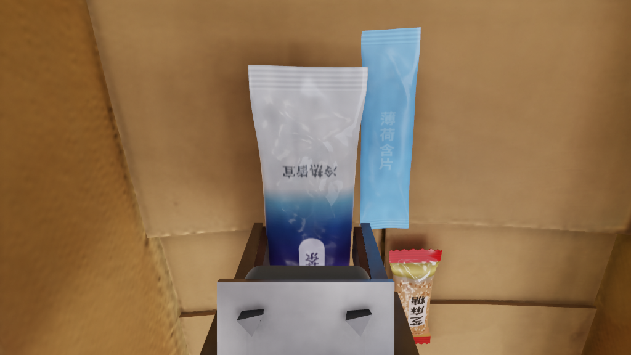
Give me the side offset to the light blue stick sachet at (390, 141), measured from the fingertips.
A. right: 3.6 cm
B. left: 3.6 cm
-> A
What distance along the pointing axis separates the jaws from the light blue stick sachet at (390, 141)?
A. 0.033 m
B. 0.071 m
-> A
